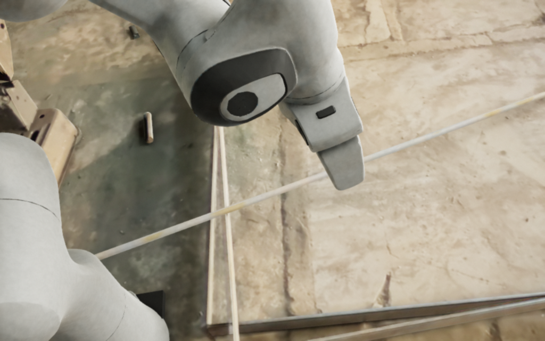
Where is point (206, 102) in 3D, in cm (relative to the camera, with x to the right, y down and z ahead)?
(-6.5, -6.6, 47.8)

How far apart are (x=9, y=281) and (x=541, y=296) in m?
0.664

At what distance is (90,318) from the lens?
22.43 inches

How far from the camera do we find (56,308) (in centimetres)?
43.8

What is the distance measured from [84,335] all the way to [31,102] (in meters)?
0.632

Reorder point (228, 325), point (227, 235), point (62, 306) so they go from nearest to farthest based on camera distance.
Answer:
point (62, 306) → point (228, 325) → point (227, 235)

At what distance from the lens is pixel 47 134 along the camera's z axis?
998 mm

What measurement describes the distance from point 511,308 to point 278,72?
456 mm

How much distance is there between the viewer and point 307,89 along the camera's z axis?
1.747 feet

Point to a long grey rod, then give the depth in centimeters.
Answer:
(296, 184), 84.4 centimeters

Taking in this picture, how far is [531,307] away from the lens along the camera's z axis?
2.170 feet

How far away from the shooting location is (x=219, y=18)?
0.504 metres

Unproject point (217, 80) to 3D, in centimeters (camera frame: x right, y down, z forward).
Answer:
(-5.2, -8.5, 46.5)

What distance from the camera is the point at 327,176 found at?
85.7 centimetres

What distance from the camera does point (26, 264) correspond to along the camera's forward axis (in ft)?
1.406

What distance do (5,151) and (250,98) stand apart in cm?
24.9

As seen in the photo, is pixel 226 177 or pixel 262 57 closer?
pixel 262 57

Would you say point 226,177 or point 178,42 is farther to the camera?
point 226,177
